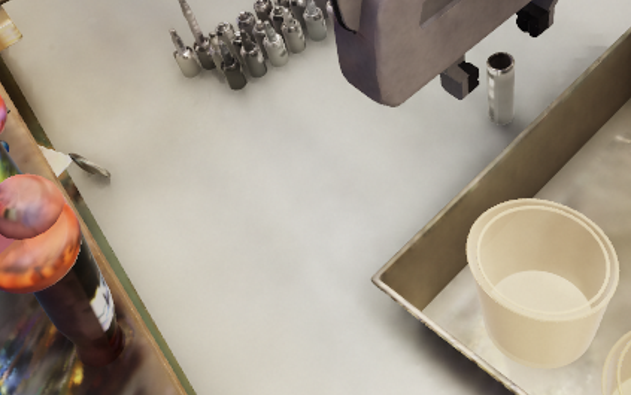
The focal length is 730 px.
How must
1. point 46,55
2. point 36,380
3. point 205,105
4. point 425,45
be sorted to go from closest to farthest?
point 36,380 < point 425,45 < point 205,105 < point 46,55

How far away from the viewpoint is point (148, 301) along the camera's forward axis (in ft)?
1.468

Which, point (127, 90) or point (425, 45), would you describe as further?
point (127, 90)

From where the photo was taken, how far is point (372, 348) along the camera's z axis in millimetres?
399

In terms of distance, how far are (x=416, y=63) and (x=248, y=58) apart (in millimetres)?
201

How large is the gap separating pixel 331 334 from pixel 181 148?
0.597 ft

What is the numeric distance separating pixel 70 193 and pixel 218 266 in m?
0.129

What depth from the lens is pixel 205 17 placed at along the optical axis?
1.935 feet

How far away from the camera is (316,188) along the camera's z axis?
1.535 ft

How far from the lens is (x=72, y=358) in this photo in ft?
1.024

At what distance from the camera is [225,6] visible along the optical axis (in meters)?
0.592

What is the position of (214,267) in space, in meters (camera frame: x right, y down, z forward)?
(-0.060, 0.042, 0.451)

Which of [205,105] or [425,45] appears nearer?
[425,45]

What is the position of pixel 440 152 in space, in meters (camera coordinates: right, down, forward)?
(0.081, -0.029, 0.463)

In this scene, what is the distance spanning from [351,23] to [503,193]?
14.4cm

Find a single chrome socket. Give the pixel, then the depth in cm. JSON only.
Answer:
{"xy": [504, 114], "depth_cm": 45.5}

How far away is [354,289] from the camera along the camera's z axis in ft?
1.381

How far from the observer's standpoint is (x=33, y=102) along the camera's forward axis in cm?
57.2
